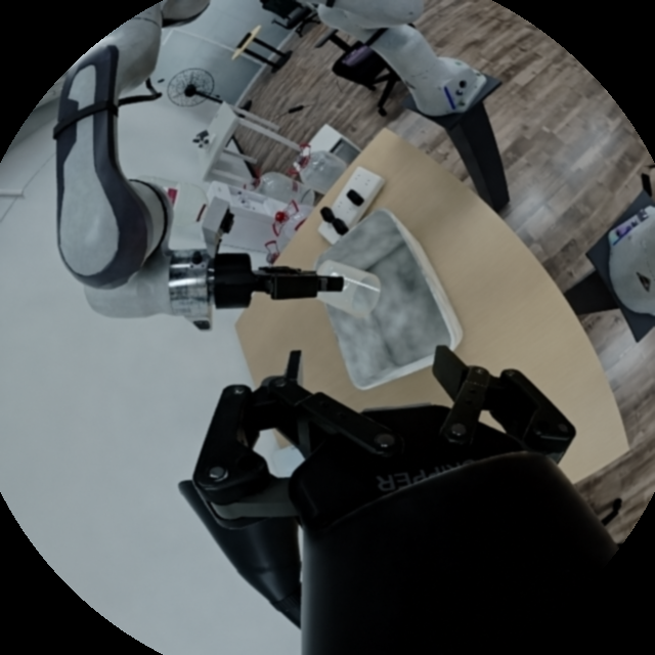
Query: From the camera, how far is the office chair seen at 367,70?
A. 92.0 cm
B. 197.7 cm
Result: A
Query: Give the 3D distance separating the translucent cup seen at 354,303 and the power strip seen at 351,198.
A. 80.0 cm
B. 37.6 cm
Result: B
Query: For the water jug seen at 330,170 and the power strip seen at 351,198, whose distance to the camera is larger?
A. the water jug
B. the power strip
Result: A
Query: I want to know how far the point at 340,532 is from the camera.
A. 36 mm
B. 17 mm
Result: A
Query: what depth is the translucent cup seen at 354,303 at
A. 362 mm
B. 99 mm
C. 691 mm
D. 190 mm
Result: A
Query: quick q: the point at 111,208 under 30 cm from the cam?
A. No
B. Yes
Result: B
